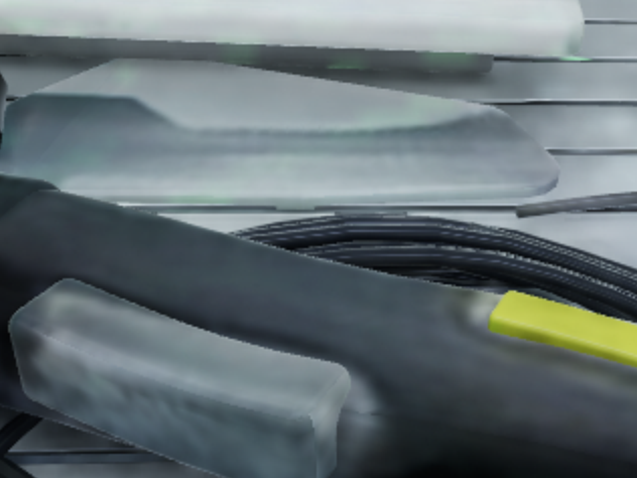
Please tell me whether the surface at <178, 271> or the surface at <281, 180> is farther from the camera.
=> The surface at <281, 180>
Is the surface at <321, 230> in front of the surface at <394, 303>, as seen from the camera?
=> No
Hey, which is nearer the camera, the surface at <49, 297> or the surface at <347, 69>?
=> The surface at <49, 297>
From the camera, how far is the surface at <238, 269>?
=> Approx. 0.214 m
